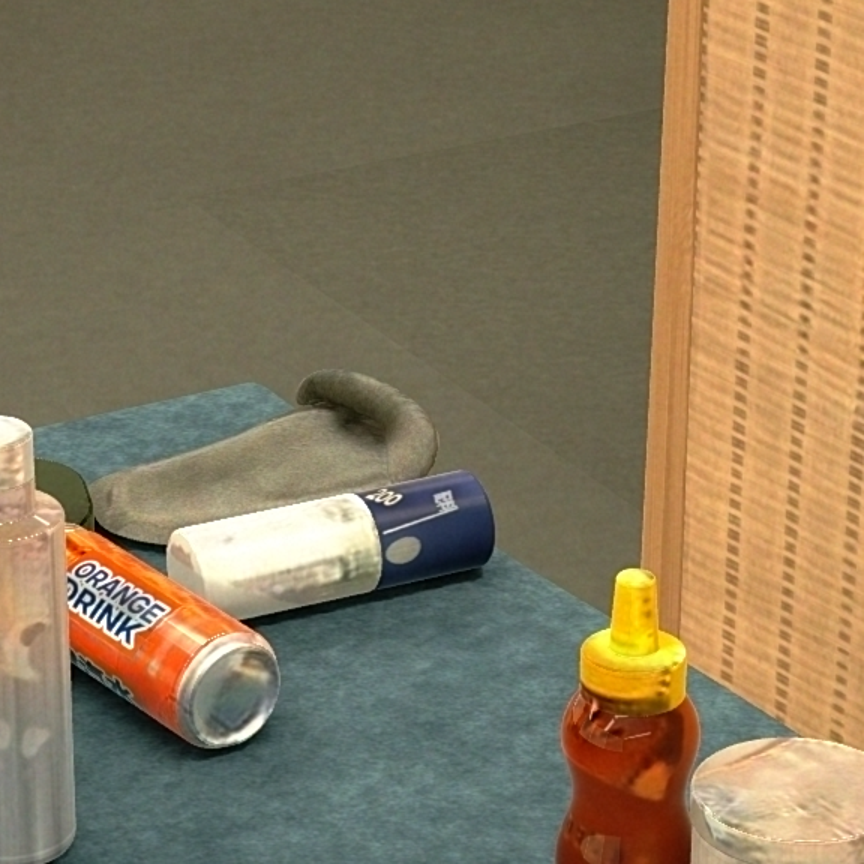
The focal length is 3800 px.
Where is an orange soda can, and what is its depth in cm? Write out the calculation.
Pixel: (165, 641)
Opposite edges: (120, 694), (185, 589)
Span in pixels = sqrt((185 - 120)^2 + (694 - 589)^2) = 123 px
Real span: about 5.5 cm
Distance from the camera = focal length * real span / span in pixels = 3800 * 5.5 / 123 = 169.9 cm
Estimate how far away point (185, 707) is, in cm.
164.8
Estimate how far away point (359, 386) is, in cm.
194.0
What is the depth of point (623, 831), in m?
1.455
